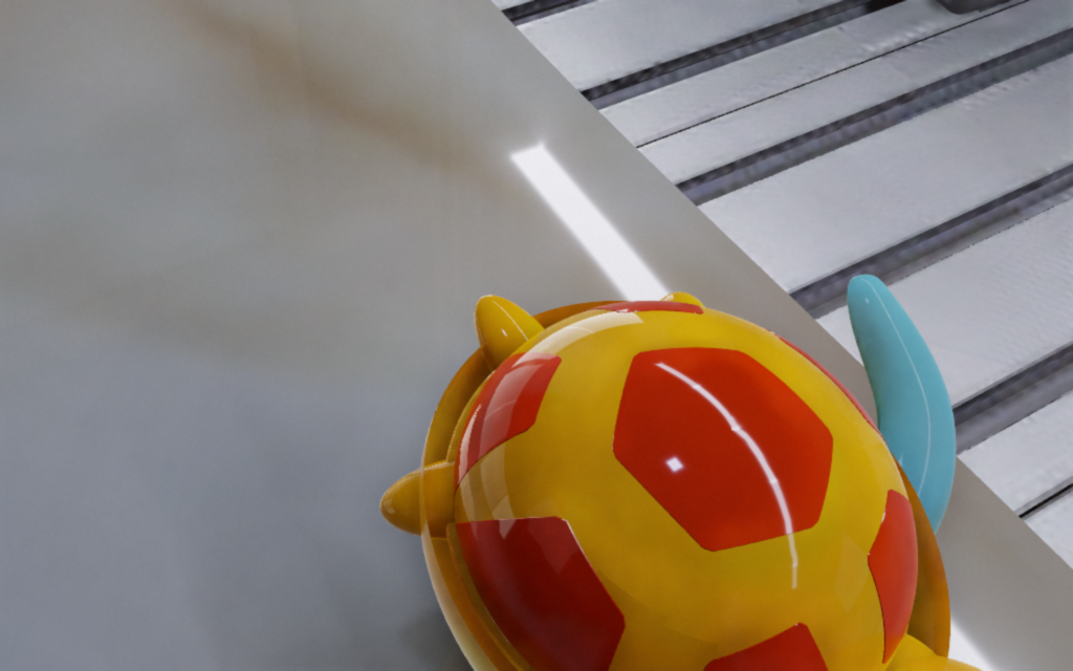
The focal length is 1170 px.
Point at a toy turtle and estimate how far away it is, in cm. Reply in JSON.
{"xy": [788, 532], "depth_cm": 13.5}
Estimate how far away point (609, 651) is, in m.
0.136
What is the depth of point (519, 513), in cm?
14.2
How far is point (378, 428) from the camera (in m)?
0.216
